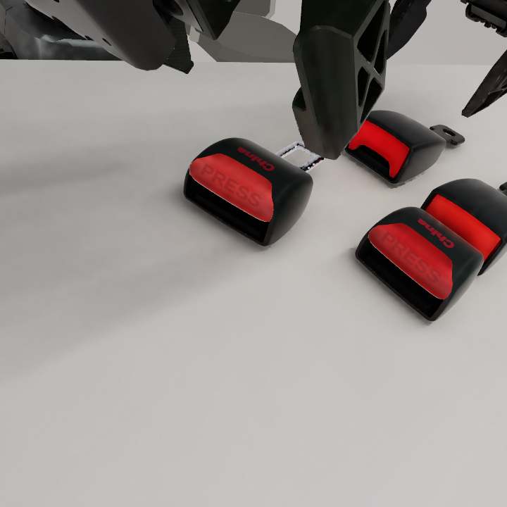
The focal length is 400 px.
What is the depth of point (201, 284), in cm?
16.5
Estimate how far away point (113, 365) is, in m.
0.13
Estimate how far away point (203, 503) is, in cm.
11.0
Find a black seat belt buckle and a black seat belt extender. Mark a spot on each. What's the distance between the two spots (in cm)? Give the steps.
Black seat belt buckle: at (388, 132), depth ≈ 26.7 cm
Black seat belt extender: at (263, 211), depth ≈ 17.8 cm
Offset across the image ≈ 9.5 cm
Depth offset = 26.7 − 17.8 = 8.9 cm
Distance = √(offset across the image² + depth offset²) = √(9.5² + 8.9²) = 13.0 cm
